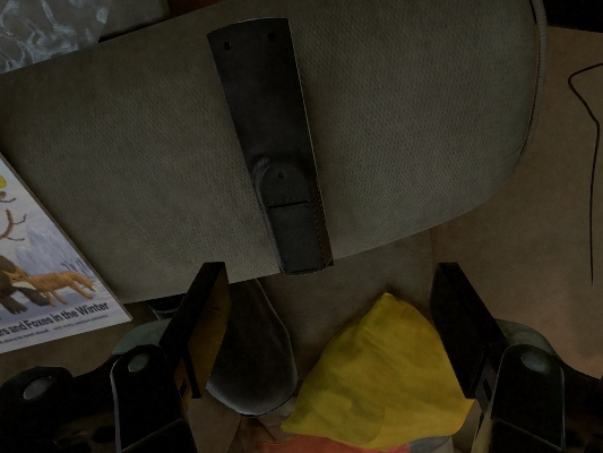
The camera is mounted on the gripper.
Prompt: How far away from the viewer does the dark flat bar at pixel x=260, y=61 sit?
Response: About 20.3 centimeters from the camera.

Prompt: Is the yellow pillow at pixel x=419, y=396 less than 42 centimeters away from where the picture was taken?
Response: no

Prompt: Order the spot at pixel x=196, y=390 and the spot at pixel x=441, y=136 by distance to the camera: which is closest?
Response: Closer: the spot at pixel x=196, y=390

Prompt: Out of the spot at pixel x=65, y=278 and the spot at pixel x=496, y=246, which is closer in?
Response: The spot at pixel x=65, y=278 sits closer.

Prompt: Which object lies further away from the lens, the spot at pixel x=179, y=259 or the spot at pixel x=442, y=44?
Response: It would be the spot at pixel x=179, y=259.

